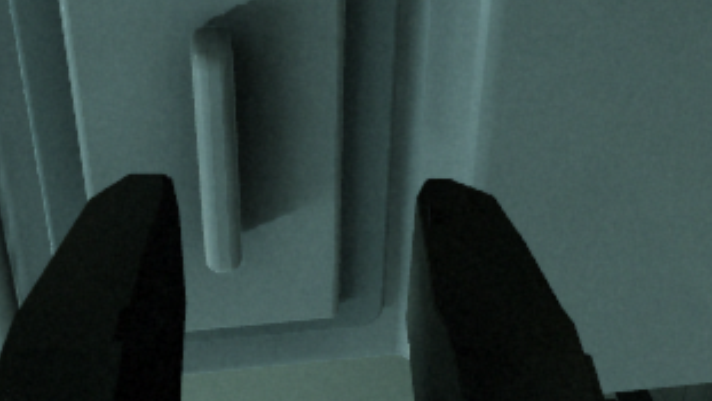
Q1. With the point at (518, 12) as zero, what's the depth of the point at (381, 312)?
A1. Roughly 6 centimetres.

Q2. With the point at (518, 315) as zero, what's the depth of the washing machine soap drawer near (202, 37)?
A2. Roughly 6 centimetres.

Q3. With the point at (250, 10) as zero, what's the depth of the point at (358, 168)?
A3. Roughly 3 centimetres.

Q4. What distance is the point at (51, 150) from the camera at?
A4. Roughly 21 centimetres.

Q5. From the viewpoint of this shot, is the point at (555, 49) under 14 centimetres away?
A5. No.

